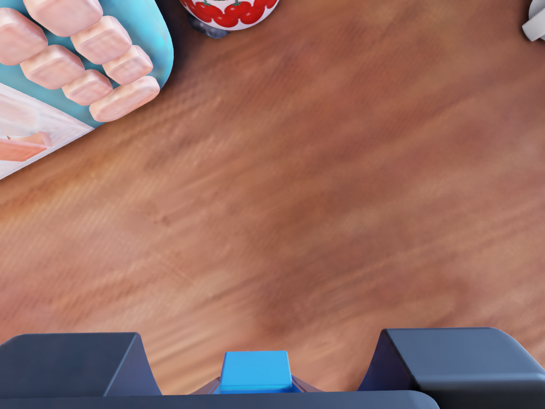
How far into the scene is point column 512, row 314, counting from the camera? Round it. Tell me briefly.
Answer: About 8in.
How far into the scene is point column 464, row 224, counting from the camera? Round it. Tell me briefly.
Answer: About 8in.
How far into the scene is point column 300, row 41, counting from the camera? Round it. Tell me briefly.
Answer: About 8in.
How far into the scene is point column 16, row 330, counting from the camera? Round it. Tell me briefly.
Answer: About 8in.
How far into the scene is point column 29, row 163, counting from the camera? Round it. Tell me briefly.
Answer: About 8in.
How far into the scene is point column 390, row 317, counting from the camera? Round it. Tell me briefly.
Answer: About 8in.
